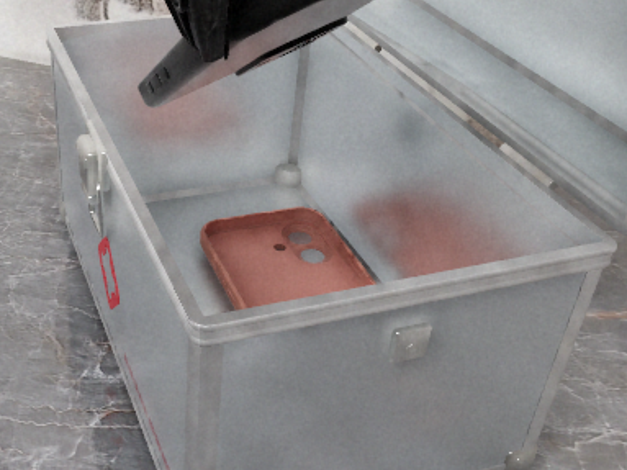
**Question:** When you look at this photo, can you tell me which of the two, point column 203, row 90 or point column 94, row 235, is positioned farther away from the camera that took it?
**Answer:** Checking point column 203, row 90 against point column 94, row 235, the farther from the camera turns out to be point column 203, row 90.

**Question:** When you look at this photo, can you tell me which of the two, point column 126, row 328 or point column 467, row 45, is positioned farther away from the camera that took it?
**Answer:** Checking point column 126, row 328 against point column 467, row 45, the farther from the camera turns out to be point column 467, row 45.

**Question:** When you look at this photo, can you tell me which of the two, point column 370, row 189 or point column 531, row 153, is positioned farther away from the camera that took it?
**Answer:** Checking point column 370, row 189 against point column 531, row 153, the farther from the camera turns out to be point column 370, row 189.

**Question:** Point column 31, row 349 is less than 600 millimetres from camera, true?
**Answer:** Yes.

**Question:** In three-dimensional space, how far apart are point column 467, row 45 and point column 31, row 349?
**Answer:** The straight-line distance between point column 467, row 45 and point column 31, row 349 is 259 millimetres.

